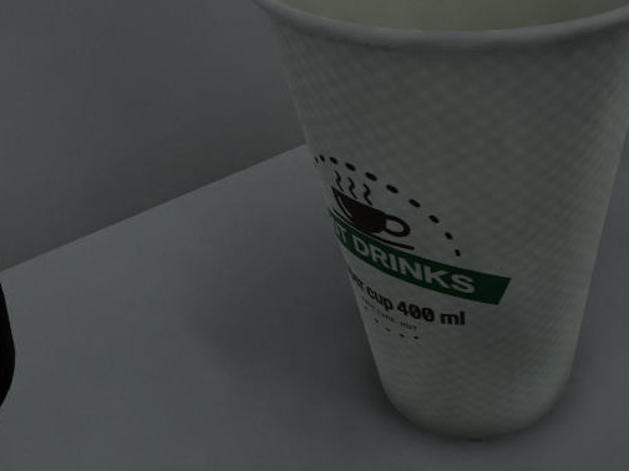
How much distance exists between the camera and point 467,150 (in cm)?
13.4

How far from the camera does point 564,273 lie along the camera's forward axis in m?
0.163

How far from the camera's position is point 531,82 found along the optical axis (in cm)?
12.4

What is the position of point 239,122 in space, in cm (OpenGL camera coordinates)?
(-3.1, 4.8, -33.1)

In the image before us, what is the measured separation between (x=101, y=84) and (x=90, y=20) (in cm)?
2.4

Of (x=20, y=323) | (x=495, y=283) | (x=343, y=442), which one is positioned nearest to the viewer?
(x=495, y=283)

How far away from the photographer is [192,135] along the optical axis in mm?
322

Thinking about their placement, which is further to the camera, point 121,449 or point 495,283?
point 121,449

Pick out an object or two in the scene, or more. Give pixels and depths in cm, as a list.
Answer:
- white paper cup [432, 202]: 14.5 cm

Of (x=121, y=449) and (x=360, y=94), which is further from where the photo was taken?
(x=121, y=449)

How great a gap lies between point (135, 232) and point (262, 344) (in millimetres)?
86

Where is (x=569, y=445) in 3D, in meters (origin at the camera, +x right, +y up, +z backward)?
(0.067, -0.056, -0.193)

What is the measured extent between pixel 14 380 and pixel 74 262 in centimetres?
5.6

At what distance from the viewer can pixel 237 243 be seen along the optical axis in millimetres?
287

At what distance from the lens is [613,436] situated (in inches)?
7.56

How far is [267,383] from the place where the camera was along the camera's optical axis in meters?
0.229

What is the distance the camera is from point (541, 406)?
0.644ft

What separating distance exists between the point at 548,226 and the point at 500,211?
0.013 meters
